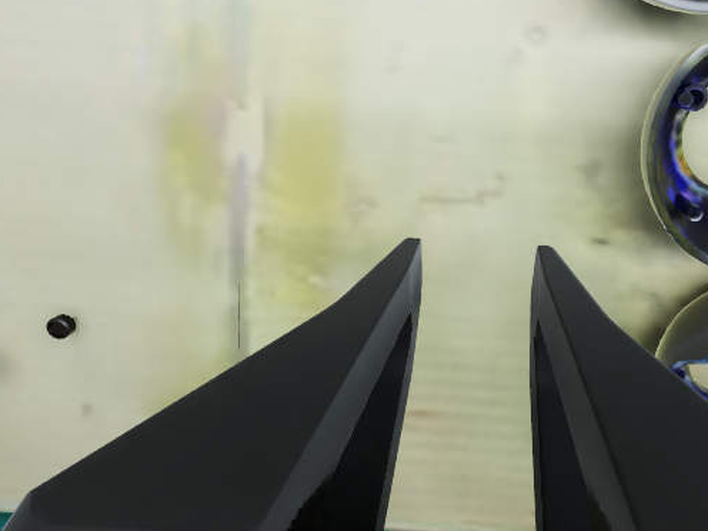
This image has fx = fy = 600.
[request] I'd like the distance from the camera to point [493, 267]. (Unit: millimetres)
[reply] Estimated at 181 millimetres.
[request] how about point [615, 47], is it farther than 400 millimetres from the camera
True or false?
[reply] False
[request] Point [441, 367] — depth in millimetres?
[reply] Depth: 196 millimetres.
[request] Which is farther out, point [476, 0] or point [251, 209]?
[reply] Point [251, 209] sits farther back.
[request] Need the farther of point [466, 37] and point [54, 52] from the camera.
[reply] Point [54, 52], by depth.
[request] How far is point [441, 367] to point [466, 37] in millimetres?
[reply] I get 103 millimetres.
